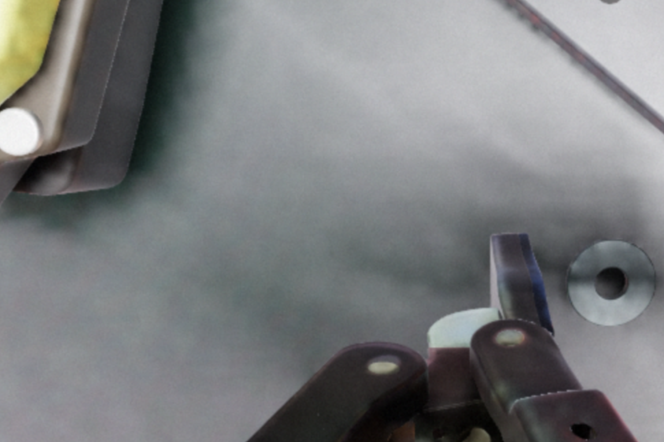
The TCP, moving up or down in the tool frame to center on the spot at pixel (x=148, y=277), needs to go 7 mm down.
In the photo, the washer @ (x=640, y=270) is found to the right of the gripper.
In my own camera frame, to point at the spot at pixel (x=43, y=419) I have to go down.
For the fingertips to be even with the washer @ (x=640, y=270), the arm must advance 14 mm.
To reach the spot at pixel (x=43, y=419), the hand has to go left.
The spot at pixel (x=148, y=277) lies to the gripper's left.
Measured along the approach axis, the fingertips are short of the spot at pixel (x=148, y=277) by 16 mm.
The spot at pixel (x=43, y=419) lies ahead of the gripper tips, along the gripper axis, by 10 mm.
